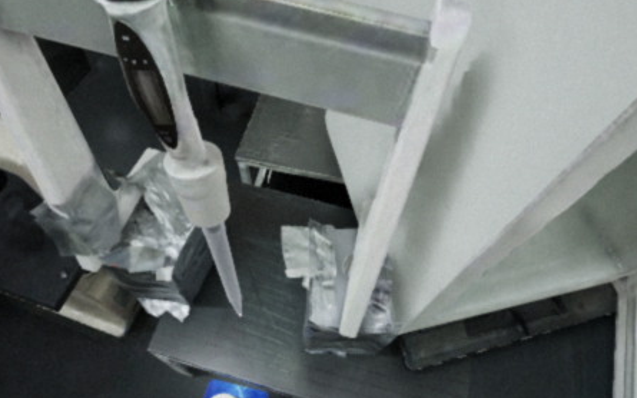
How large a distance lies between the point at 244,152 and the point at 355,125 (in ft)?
0.72

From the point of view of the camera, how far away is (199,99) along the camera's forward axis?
90.5 cm

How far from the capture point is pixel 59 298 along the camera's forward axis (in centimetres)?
47.4

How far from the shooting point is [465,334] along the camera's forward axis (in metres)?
0.48

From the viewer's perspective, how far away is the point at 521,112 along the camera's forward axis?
0.710 feet

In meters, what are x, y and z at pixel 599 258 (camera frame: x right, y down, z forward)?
(0.353, 0.075, 0.496)

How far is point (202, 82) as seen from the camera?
3.061 ft

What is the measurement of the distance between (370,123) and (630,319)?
390 millimetres

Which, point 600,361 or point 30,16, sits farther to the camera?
point 600,361

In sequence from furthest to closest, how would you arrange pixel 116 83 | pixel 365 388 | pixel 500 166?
1. pixel 116 83
2. pixel 365 388
3. pixel 500 166

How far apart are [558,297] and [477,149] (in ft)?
1.24

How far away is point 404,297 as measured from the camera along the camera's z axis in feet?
1.36

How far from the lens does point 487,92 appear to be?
0.24 m

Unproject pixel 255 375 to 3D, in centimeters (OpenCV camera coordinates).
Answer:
(-7.3, 20.8, 46.2)

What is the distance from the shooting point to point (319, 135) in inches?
26.23

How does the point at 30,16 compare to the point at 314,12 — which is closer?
the point at 314,12

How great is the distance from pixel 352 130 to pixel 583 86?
33.0 centimetres
